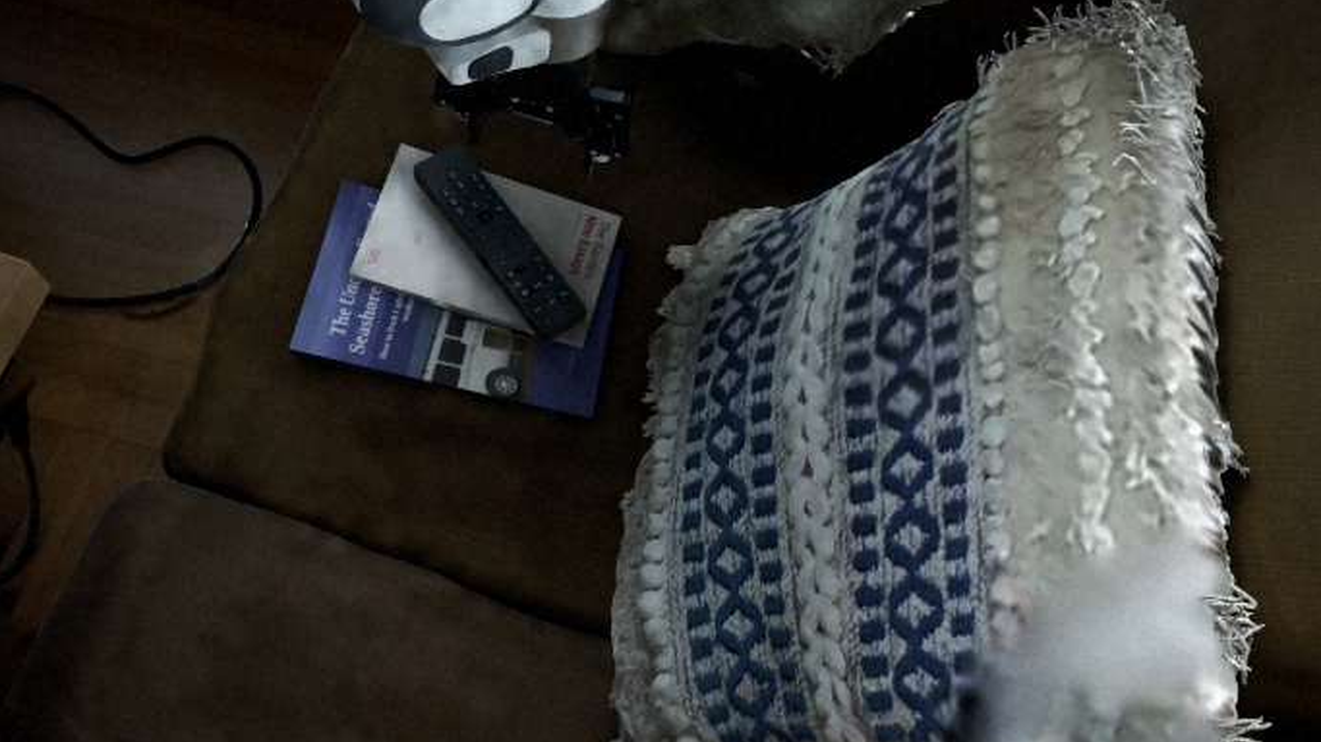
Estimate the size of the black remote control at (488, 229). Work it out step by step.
Actual span ≈ 17.6 cm
Edges: (432, 156), (568, 331)
Apparent span = sqrt((568 - 432)^2 + (331 - 156)^2) = 222 px
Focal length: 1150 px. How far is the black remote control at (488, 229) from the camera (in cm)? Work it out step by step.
Distance from the camera = focal length * actual span / apparent span = 1150 * 17.6 / 222 = 91.2 cm
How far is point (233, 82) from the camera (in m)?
1.46
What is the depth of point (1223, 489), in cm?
62.9
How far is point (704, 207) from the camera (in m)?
1.00
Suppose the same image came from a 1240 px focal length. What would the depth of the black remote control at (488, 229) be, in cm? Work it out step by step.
Distance from the camera = focal length * actual span / apparent span = 1240 * 17.6 / 222 = 98.3 cm
